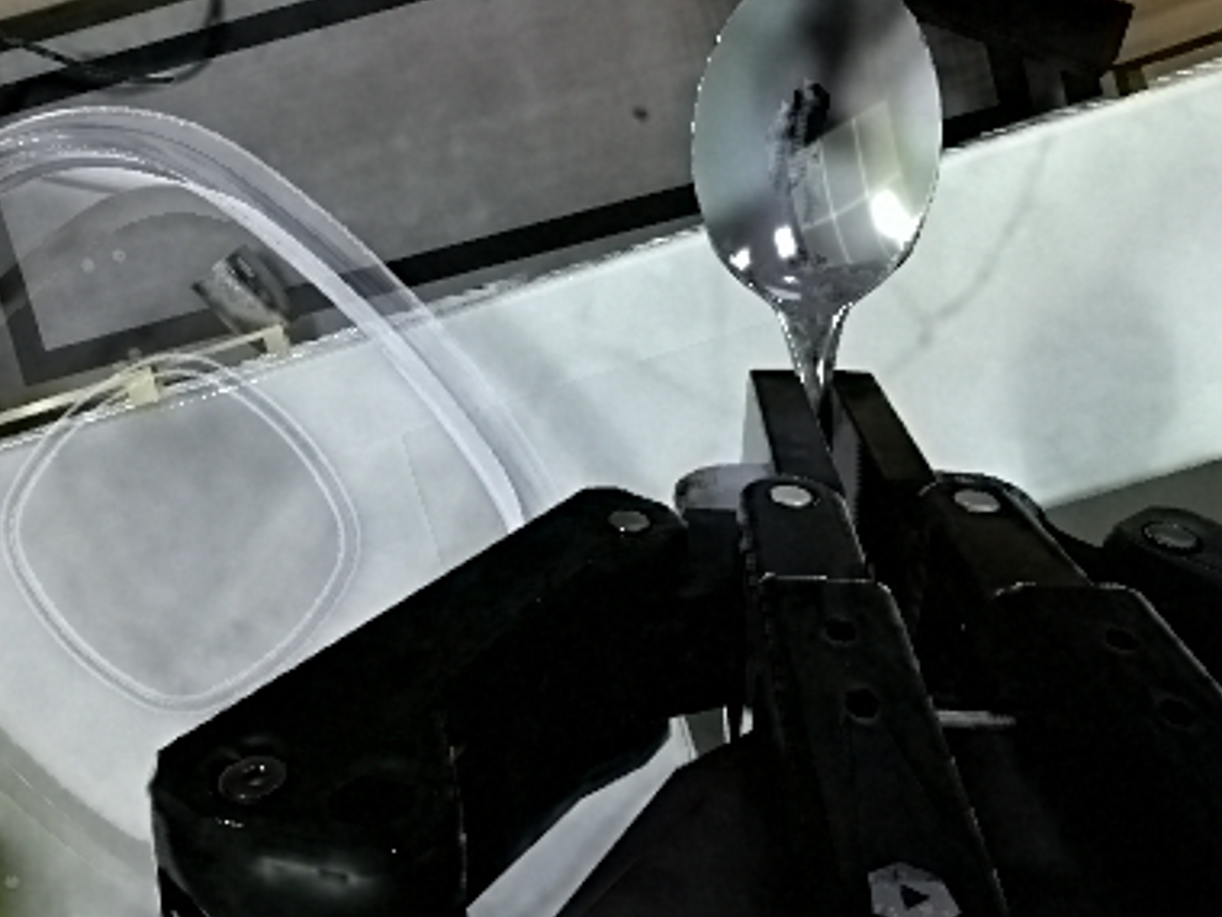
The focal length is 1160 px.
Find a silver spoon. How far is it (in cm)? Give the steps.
Position in the image: (766, 136)
Endpoints: (691, 146), (919, 237)
Size in pixels = √((919 − 691)² + (237 − 146)²) = 245 px
Real size ≈ 3.5 cm
Depth = focal length × real size / size in pixels = 1160 × 3.5 / 245 = 16.6 cm
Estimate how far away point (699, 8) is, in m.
1.156
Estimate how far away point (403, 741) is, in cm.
8.7
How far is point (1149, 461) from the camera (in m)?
0.263
